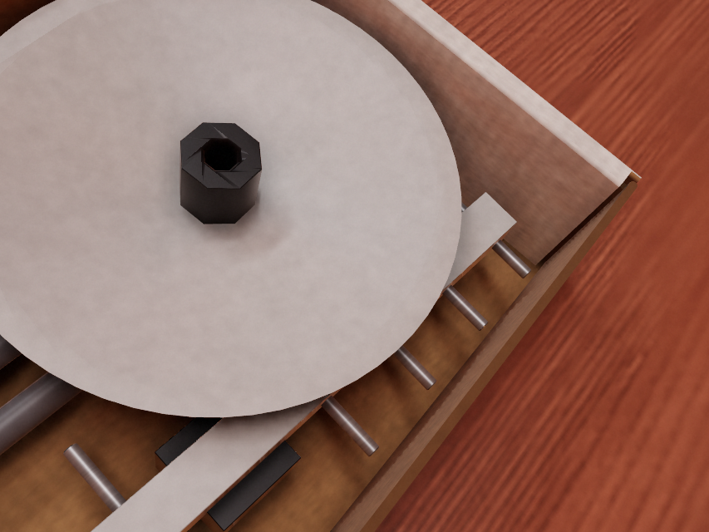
**How far is pixel (142,495) from where the picture was taken?**
17.8 centimetres

**How far is pixel (71,344) from where the picture was taken?**
17.6 centimetres

**How far is pixel (558,118) from where the picture was taken?**
22.5 centimetres

